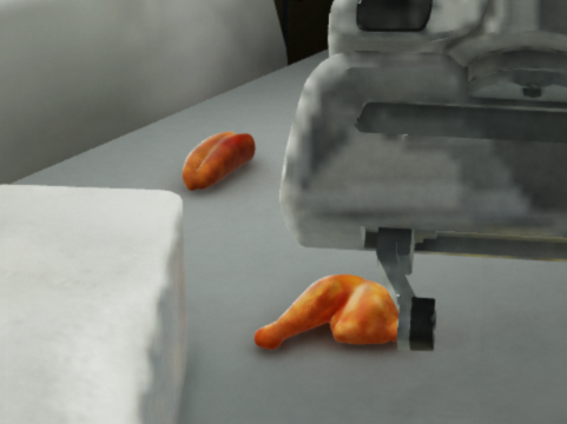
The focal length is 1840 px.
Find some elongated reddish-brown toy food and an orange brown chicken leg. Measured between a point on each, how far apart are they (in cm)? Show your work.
Elongated reddish-brown toy food: at (223, 153), depth: about 107.1 cm
Orange brown chicken leg: at (348, 309), depth: about 87.7 cm
Difference in the image plane: about 12.4 cm
Depth difference = 107.1 - 87.7 = 19.4 cm
Straight-line distance = sqrt(difference in the image plane^2 + depth difference^2) = sqrt(12.4^2 + 19.4^2) = 23.0 cm
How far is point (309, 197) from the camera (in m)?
0.746
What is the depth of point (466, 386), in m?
0.839
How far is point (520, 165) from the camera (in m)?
0.750
